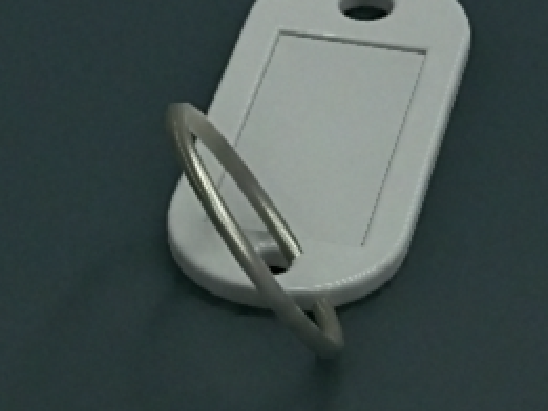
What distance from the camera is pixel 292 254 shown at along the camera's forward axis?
25.1 centimetres

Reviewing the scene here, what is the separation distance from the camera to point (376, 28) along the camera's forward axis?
0.909 feet

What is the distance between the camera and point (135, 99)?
274 mm

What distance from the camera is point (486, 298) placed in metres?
0.251

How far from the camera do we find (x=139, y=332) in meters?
0.248

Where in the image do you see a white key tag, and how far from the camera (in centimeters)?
(299, 110), 26.8 centimeters

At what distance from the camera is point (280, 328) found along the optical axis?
248 millimetres
